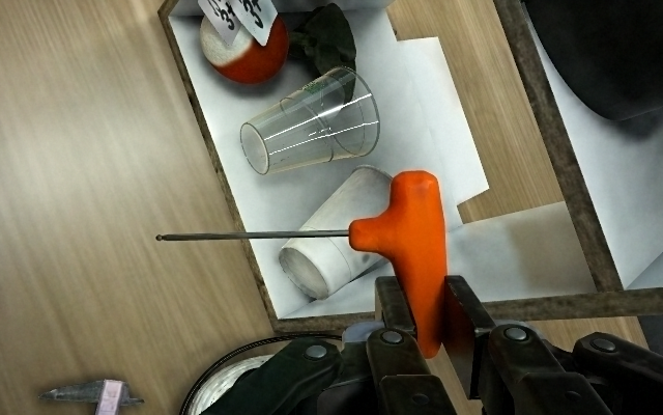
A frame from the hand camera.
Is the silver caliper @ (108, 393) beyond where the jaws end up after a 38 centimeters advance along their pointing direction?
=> nope
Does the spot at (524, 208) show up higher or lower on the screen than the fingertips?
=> higher
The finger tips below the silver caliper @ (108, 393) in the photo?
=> nope
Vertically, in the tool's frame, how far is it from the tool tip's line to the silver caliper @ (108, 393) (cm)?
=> 15.4 centimeters down
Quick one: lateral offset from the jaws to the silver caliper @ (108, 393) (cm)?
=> 18.7 centimeters left
